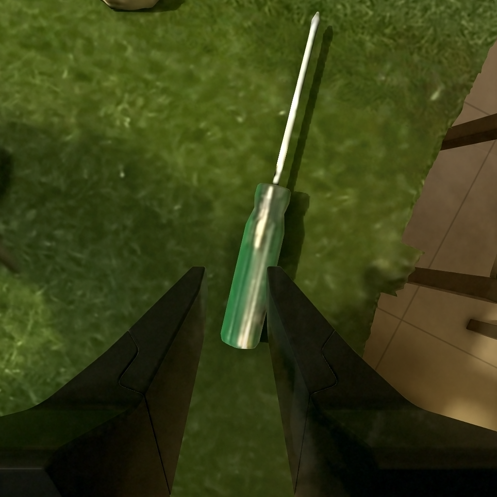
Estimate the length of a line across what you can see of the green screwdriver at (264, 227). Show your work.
Actual size ≈ 18.2 cm
Endpoints: (237, 347), (314, 16)
Size in pixels = sqrt((314 - 237)^2 + (347 - 16)^2) = 340 px
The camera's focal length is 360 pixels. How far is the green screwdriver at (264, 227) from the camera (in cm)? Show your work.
Distance = focal length * actual size / size in pixels = 360 * 18.2 / 340 = 19.3 cm
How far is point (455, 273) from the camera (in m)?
0.54
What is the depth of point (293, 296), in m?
0.09
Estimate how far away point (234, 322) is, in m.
0.19
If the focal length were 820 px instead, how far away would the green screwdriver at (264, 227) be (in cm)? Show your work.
Distance = focal length * actual size / size in pixels = 820 * 18.2 / 340 = 43.9 cm
